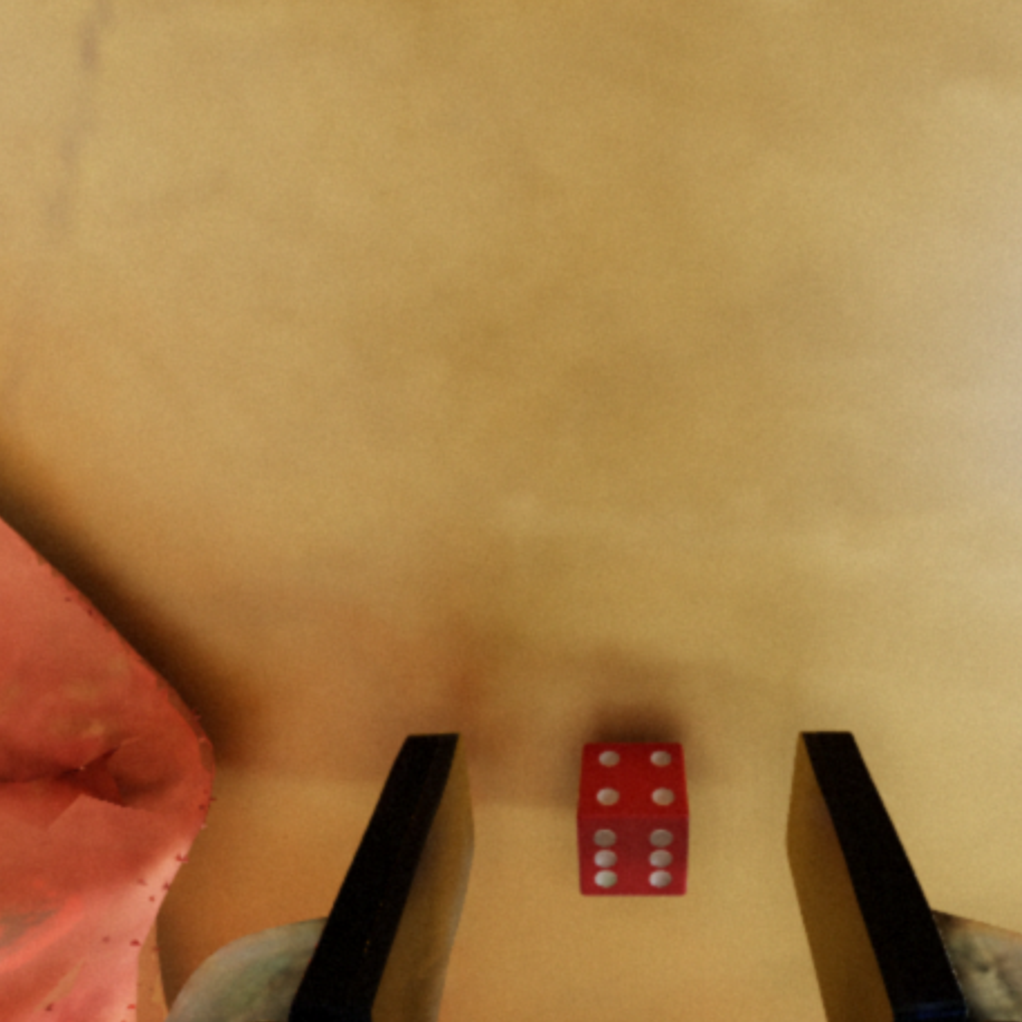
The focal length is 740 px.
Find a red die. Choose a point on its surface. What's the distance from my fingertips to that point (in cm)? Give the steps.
Where the fingertips would meet: pixel (629, 776), depth ≈ 10.1 cm
Red die: pixel (622, 826), depth ≈ 9.5 cm
Ahead = object depth - fingertip depth = 9.5 - 10.1 = -0.6 cm
Right of the fingertips ≈ -0.1 cm
Down from the fingertips ≈ 0.4 cm
Distance = sqrt(ahead^2 + right^2 + down^2) = sqrt((-0.6)^2 + (-0.1)^2 + 0.4^2) = 0.7 cm
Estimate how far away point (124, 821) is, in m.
0.091
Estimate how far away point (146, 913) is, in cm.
9.9
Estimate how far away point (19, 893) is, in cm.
8.7
